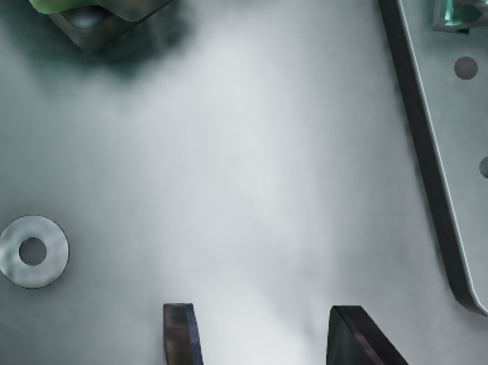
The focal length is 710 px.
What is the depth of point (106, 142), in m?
0.189
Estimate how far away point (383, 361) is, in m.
0.135
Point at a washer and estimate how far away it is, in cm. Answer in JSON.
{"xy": [54, 264], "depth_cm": 18.4}
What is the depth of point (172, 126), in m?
0.189
